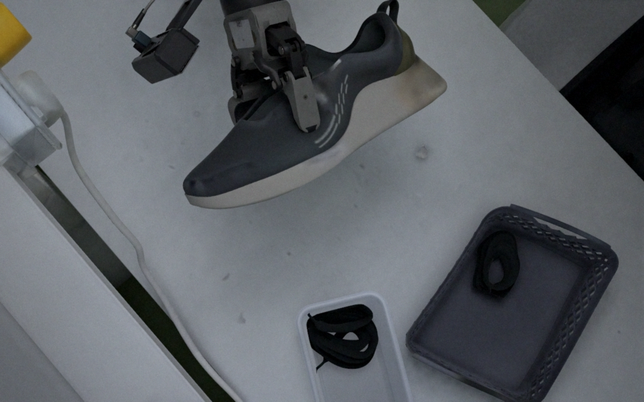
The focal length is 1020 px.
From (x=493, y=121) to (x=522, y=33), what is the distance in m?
0.487

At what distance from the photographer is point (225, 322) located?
1.112 m

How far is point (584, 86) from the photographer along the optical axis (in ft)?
5.255

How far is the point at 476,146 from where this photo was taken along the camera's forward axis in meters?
1.156

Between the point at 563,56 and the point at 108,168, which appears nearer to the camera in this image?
the point at 108,168

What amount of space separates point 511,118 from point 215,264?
1.230ft

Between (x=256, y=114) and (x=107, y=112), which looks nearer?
(x=256, y=114)

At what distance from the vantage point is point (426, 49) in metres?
1.174

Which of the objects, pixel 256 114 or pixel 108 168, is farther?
pixel 108 168

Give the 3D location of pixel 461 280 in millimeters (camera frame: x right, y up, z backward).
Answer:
(155, -88, -1125)

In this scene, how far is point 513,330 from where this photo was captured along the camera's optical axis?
111.8 cm

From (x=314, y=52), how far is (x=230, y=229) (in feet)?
0.810

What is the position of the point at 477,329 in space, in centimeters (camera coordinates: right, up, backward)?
(17.1, -14.2, -111.7)

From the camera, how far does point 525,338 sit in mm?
1117

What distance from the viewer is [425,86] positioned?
37.62 inches

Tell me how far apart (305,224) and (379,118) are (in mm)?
242

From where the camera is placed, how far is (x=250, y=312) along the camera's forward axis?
3.658 ft

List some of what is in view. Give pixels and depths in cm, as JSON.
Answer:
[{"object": "dark plastic basket", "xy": [481, 326], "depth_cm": 111.7}, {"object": "coiled black flat lace", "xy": [336, 353], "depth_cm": 109.1}, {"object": "white cable", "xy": [135, 240], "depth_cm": 104.0}, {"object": "dark grey sneaker", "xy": [404, 87], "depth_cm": 94.5}]
